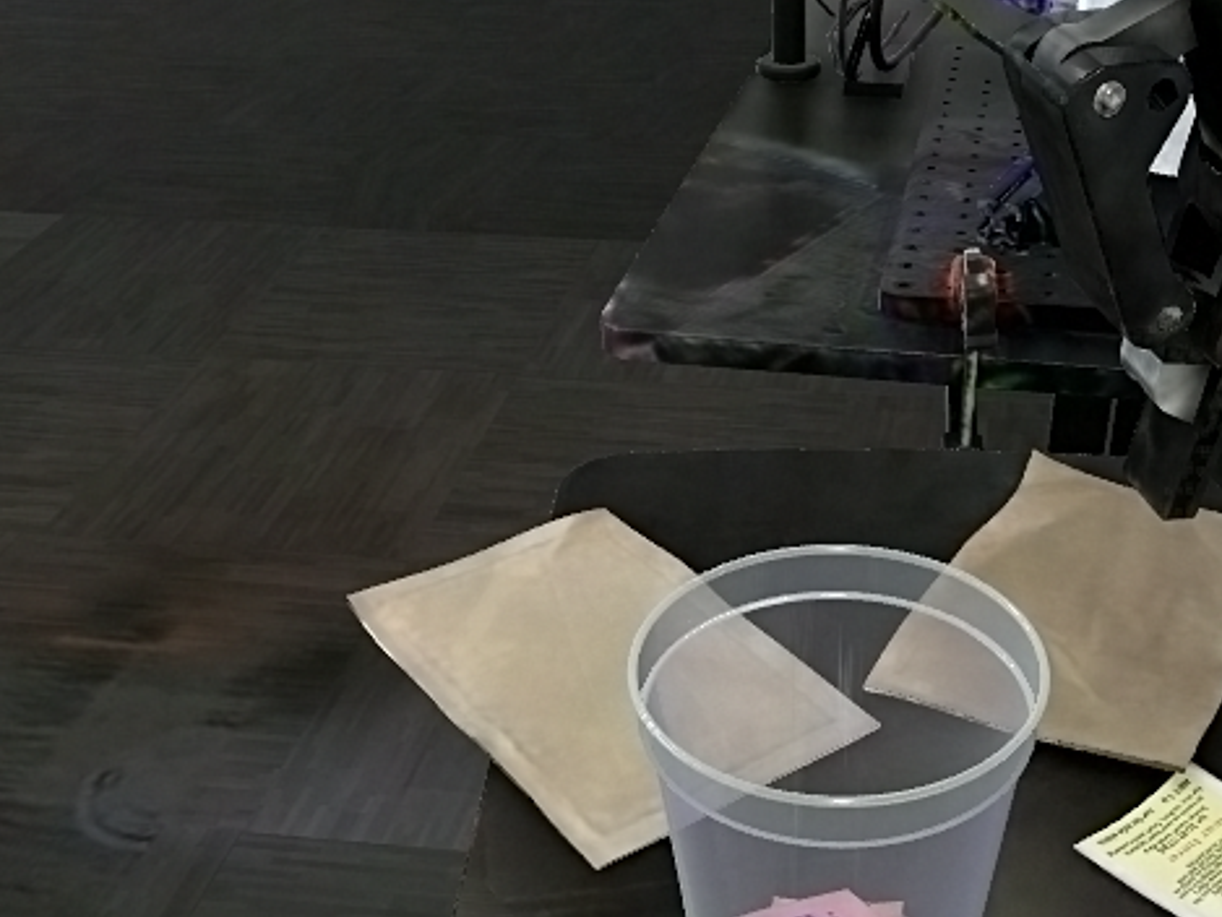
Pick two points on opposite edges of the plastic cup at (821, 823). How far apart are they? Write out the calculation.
Actual span ≈ 7.8 cm
Endpoints: (675, 858), (1018, 778)
Span in the image = √((1018 − 675)² + (858 − 778)²) = 352 px
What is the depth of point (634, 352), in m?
0.80
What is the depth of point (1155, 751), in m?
0.47
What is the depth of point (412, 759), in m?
1.99
